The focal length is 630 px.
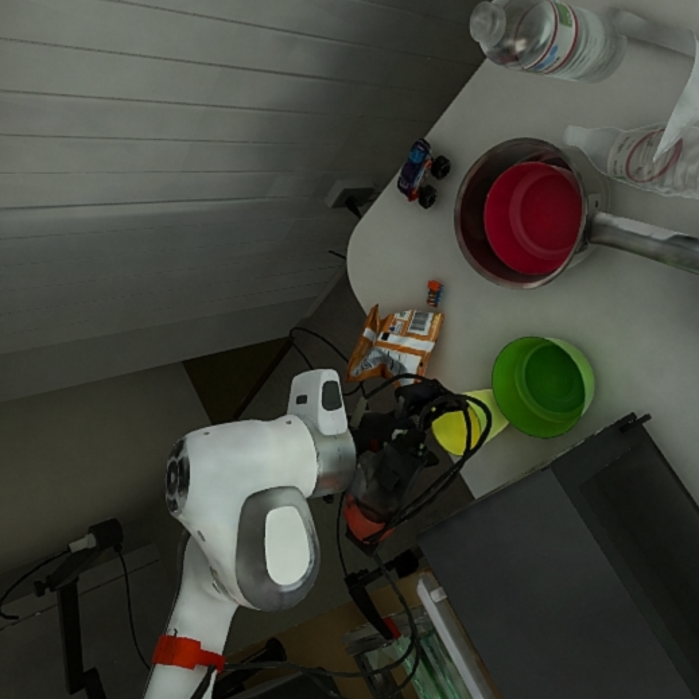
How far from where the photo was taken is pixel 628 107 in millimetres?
638

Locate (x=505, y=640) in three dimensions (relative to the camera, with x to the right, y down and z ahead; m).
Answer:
(0.154, 0.287, 0.613)

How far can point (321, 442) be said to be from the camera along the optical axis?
61.4 cm

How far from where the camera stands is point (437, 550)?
658 mm

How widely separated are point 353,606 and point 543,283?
806 mm

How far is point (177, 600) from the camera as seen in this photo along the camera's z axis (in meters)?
0.639

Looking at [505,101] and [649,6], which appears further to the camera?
[505,101]

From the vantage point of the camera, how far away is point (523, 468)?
808 mm

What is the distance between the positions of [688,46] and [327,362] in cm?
173.4

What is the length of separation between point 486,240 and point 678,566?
39.0 centimetres

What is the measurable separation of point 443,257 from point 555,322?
0.178 m

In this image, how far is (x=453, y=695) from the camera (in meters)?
0.988

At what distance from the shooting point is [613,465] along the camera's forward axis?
59.3 cm

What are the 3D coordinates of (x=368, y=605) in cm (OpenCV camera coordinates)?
(3.2, 43.7, 106.0)

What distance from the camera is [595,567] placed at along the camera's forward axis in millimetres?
527

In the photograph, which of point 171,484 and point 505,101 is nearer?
point 171,484

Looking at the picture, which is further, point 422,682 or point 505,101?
point 422,682
